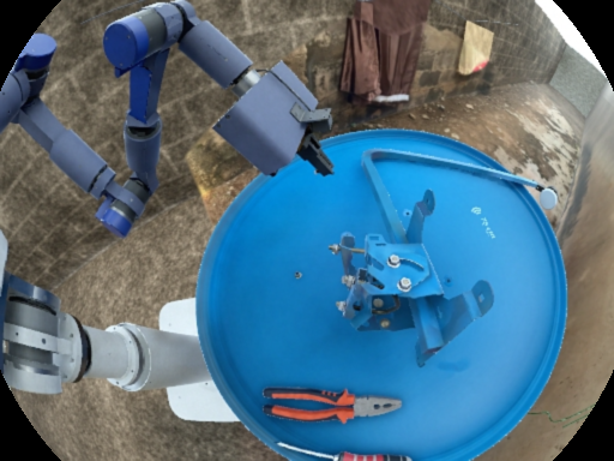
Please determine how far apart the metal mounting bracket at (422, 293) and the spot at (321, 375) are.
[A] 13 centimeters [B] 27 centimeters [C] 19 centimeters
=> [C] 19 centimeters
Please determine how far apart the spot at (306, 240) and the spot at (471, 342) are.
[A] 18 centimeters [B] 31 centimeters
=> [B] 31 centimeters
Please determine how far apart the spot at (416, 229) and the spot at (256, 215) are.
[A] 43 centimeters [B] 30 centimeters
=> [B] 30 centimeters
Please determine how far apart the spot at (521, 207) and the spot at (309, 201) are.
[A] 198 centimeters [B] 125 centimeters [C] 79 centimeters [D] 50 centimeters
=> [D] 50 centimeters
